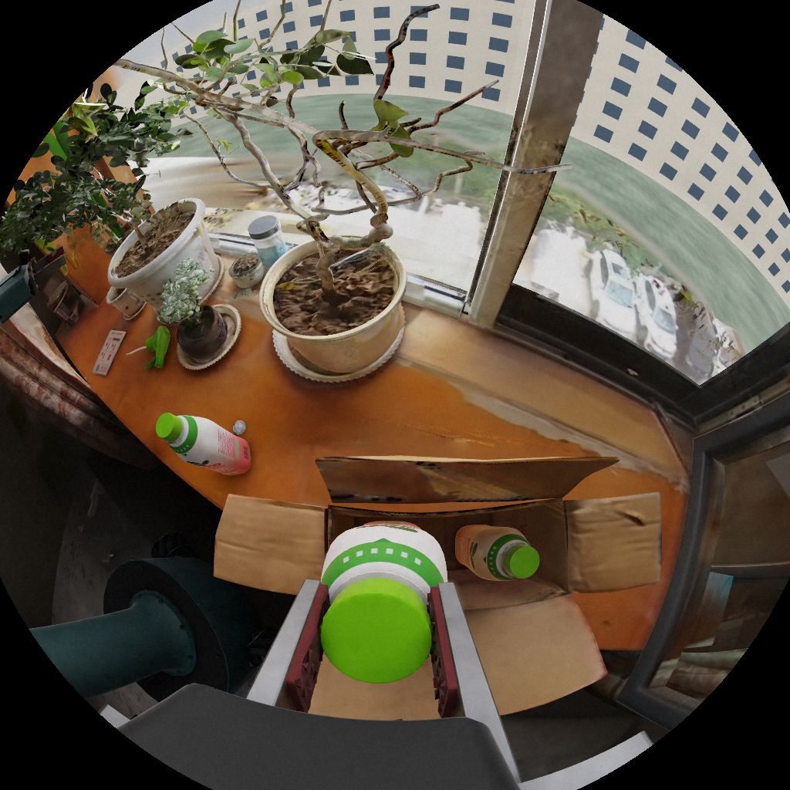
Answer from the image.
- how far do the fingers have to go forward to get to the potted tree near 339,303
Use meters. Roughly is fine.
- The gripper's remaining advance to be level with the potted tree near 339,303 is 0.33 m.
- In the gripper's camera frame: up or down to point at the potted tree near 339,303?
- To aim directly at the potted tree near 339,303, the end effector must shift, in its own camera frame, up.
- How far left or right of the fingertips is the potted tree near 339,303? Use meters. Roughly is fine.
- Centering the tool tip on the potted tree near 339,303 calls for a sideways translation of 0.07 m left.
